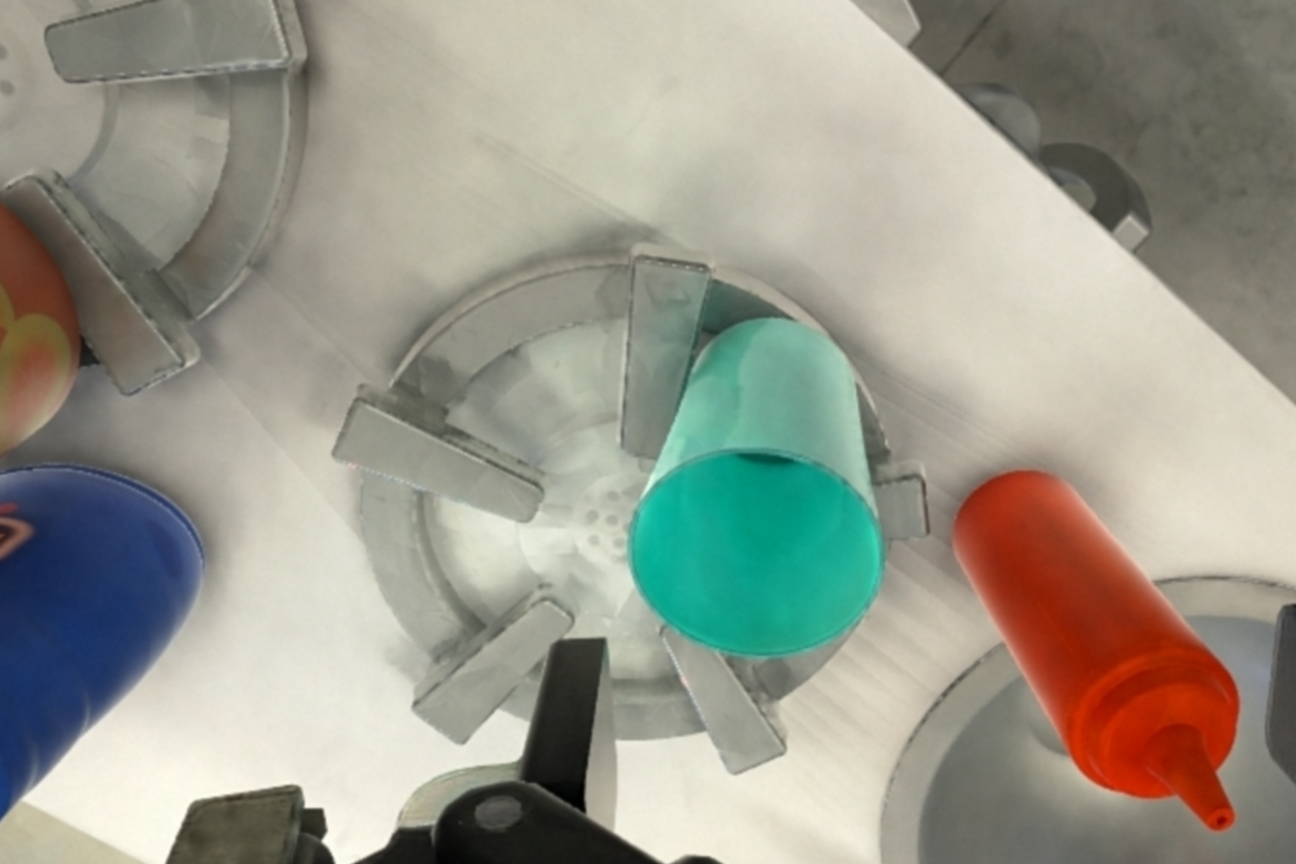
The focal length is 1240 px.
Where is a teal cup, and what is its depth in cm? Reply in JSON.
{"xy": [729, 529], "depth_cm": 27.5}
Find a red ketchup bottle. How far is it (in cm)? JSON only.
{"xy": [1009, 529], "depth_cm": 29.3}
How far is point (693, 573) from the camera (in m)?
0.258
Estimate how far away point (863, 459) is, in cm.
24.5
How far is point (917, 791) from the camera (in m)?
0.354
